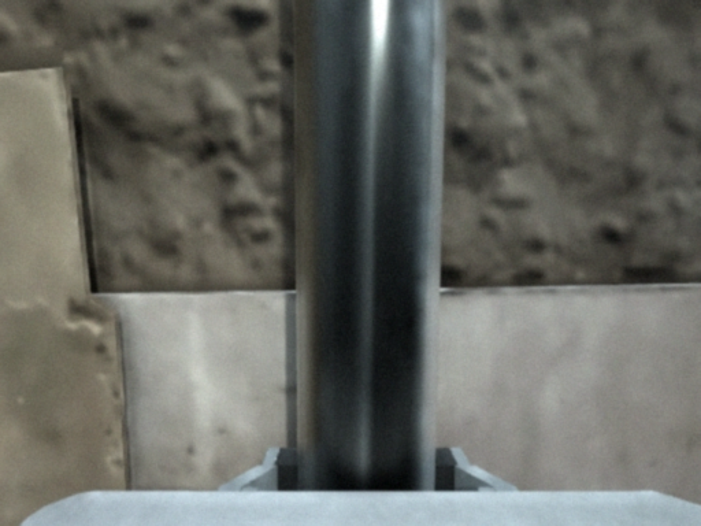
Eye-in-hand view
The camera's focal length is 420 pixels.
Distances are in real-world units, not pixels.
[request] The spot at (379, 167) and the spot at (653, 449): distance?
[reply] 0.196 metres
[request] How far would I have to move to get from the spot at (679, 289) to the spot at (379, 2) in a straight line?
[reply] 0.183 metres
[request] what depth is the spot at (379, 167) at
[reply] 0.128 metres
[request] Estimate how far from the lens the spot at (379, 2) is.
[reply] 0.123 metres
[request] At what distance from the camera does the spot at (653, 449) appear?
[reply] 0.203 metres
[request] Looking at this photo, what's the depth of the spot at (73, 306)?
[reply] 0.184 metres
